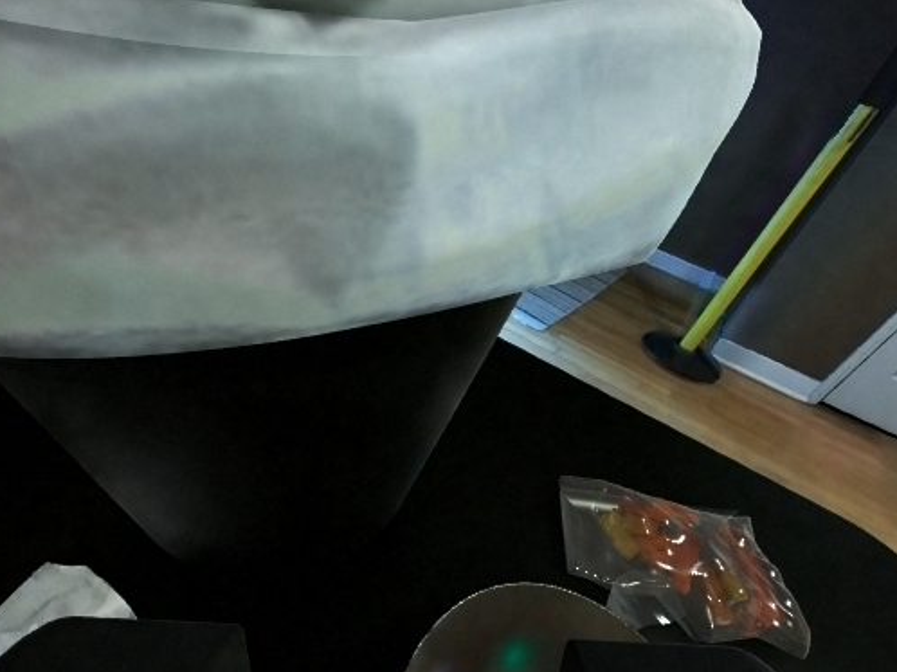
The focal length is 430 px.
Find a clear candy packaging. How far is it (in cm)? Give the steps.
Pixel: (656, 550)
Opposite edges: (564, 542), (790, 593)
Apparent size = √((790 - 564)² + (593 - 542)²) = 232 px
Actual size ≈ 12.7 cm
Depth = focal length · actual size / apparent size = 430 · 12.7 / 232 = 23.5 cm
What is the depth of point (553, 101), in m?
0.06
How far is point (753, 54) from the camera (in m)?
0.08
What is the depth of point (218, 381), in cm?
10.1
